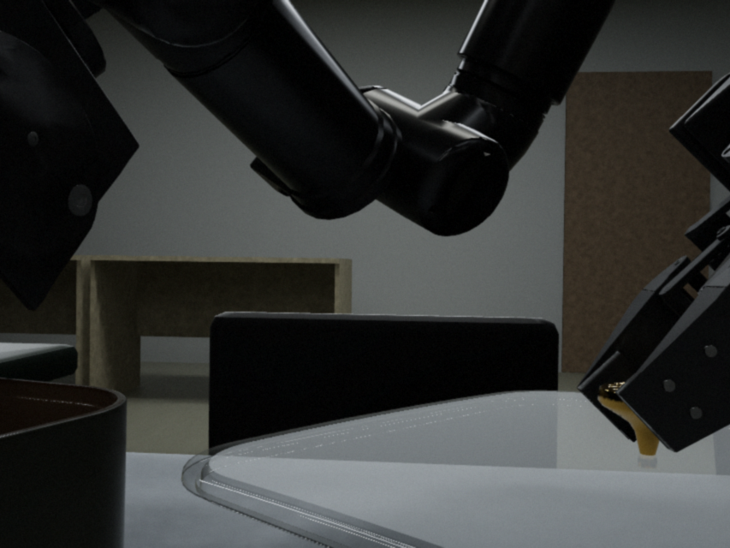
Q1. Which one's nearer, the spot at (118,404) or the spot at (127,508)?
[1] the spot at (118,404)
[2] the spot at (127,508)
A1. 1

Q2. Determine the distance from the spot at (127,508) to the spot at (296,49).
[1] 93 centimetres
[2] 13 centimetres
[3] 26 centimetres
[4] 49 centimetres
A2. 3

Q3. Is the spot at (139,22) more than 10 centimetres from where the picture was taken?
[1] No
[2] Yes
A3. 2

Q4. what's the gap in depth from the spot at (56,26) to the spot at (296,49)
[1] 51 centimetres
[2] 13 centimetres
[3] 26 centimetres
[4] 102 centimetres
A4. 2

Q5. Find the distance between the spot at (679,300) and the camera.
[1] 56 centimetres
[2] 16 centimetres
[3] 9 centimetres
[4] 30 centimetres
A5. 4

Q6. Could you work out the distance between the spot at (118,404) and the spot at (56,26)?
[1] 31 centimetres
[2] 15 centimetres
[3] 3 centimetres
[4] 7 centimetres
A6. 2

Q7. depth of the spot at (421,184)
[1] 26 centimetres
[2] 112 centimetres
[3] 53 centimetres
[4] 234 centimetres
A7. 3

